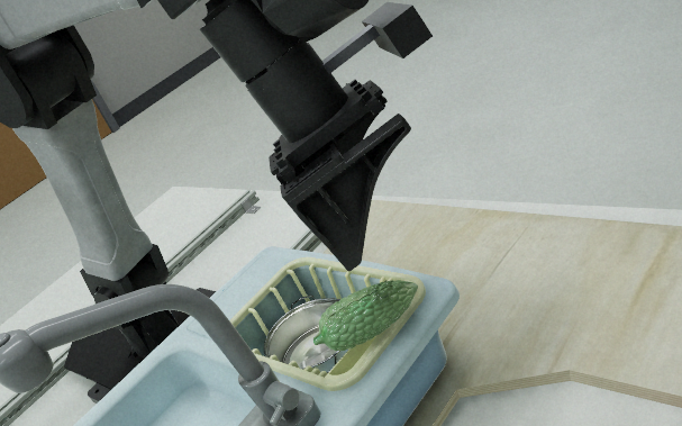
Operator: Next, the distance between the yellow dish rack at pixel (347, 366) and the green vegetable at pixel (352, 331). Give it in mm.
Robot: ~45 millimeters
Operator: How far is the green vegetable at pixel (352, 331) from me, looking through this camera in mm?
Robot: 559 millimeters from the camera.
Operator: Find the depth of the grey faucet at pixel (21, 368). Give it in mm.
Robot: Approximately 400 millimeters.
